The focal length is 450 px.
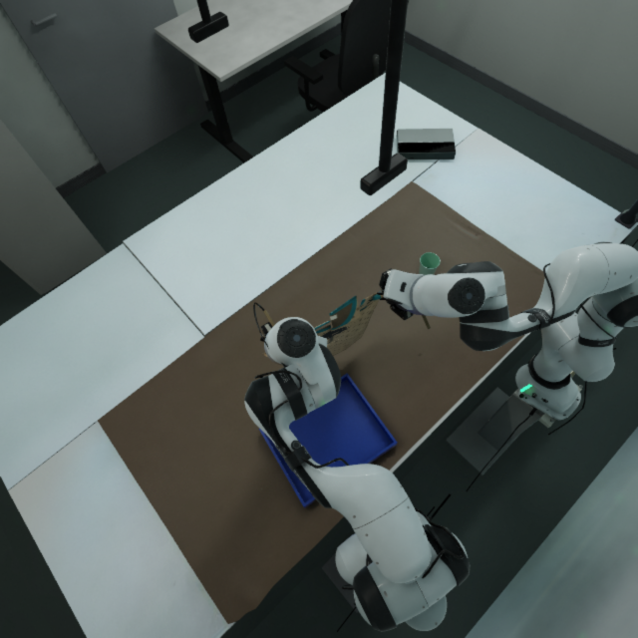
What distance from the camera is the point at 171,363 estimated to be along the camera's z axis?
166.7 cm

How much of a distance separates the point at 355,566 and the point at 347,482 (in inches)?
17.07

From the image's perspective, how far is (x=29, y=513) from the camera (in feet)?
4.760

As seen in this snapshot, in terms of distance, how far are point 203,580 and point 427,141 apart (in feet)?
6.393

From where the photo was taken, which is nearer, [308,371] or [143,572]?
[308,371]

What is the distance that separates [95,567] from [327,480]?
3.411 feet

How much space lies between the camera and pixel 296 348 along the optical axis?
781mm

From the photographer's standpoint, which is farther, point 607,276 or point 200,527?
point 200,527

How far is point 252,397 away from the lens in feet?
2.632

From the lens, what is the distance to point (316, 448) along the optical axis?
4.884 feet

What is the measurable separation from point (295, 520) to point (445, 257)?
113.3 cm

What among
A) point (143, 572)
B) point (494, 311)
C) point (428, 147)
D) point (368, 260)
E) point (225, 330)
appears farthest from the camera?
point (428, 147)

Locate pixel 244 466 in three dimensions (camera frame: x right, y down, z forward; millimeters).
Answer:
(-244, 484, 1480)

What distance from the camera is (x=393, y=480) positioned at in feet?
2.512

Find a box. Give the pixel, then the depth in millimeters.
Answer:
(436, 147), 2057 millimeters

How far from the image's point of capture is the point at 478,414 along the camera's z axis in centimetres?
224.3

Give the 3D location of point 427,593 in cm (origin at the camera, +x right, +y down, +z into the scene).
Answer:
(18.4, 46.8, 76.7)

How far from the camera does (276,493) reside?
1.433 metres
